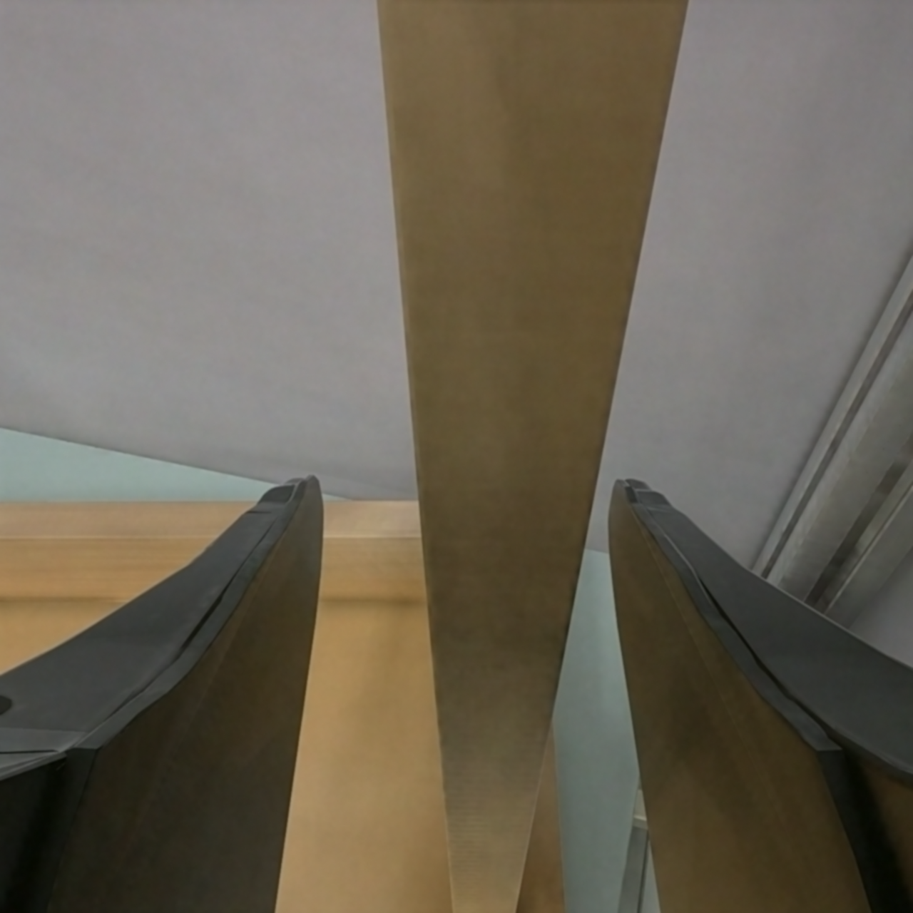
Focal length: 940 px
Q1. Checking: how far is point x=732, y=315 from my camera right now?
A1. 262 millimetres from the camera.

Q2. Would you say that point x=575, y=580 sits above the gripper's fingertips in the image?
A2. No.

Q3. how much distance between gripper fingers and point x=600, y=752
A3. Point x=600, y=752 is 229 millimetres away.

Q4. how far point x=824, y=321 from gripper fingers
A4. Estimated at 157 millimetres.

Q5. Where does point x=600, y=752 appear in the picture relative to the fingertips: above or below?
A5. In the picture, point x=600, y=752 is below the fingertips.

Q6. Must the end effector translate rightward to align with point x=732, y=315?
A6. Yes

